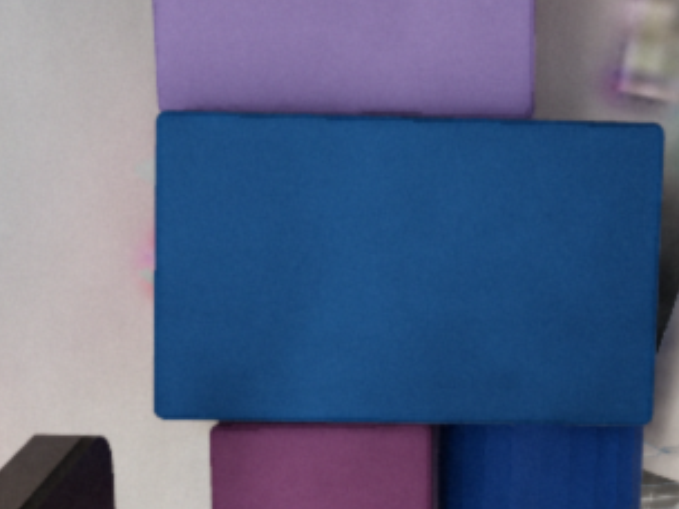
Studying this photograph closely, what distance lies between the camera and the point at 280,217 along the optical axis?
175mm

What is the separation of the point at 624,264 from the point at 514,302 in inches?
0.57

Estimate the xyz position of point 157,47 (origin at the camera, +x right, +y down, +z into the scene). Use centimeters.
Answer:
(-2.4, -2.7, 18.4)

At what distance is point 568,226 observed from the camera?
170mm

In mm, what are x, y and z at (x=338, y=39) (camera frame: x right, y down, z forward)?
(0, -28, 180)

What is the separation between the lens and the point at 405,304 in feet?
0.568

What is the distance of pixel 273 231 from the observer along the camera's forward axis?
17.5cm

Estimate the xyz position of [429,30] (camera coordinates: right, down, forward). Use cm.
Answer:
(1.2, -2.9, 17.8)

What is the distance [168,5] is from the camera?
18.3 centimetres

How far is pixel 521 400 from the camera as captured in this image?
17.1 cm

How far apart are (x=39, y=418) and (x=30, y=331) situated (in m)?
0.015

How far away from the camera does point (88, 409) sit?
0.246 m

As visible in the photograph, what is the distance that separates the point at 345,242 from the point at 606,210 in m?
0.033

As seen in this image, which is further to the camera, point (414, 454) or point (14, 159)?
point (14, 159)

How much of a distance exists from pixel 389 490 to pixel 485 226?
0.119 ft

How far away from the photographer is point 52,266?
24.6 centimetres

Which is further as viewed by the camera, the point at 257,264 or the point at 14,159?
the point at 14,159

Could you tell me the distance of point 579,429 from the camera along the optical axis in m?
0.174
